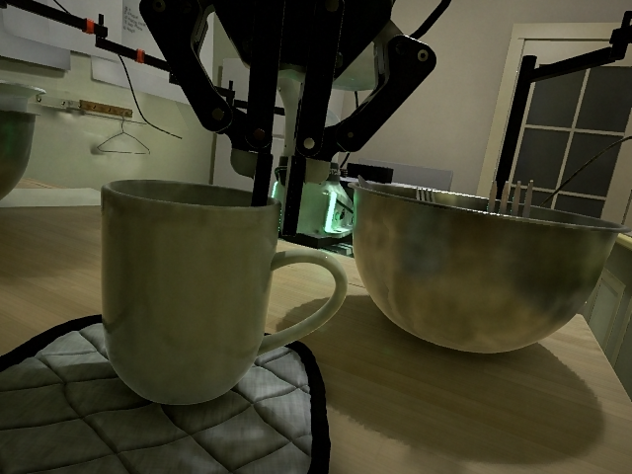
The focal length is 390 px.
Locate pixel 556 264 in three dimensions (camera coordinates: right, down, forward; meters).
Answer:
(0.150, 0.017, 0.246)

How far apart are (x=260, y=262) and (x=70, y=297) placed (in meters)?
0.214

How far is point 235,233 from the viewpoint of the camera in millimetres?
163

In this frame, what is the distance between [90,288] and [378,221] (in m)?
0.244

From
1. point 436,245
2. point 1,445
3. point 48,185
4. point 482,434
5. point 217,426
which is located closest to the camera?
point 1,445

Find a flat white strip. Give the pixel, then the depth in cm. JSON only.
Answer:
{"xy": [38, 196], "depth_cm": 67.5}

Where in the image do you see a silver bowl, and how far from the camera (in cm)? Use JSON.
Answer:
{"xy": [459, 300], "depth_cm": 26.1}

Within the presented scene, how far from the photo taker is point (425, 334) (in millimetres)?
300

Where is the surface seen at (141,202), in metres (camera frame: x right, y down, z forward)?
(-0.067, -0.013, 0.153)

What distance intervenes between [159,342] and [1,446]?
0.060 m

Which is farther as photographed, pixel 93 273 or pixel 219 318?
pixel 93 273

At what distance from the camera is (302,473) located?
0.525 ft

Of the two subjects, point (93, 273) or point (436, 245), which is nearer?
point (436, 245)

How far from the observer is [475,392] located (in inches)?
10.00

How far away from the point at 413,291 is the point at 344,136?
14.0 centimetres

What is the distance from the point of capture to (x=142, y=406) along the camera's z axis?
0.190 metres

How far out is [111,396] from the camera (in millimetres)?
187

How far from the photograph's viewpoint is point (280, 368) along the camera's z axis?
23.6 cm

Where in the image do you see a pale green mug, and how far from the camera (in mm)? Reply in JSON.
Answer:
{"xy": [156, 238], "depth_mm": 154}

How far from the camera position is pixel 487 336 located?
0.274 m
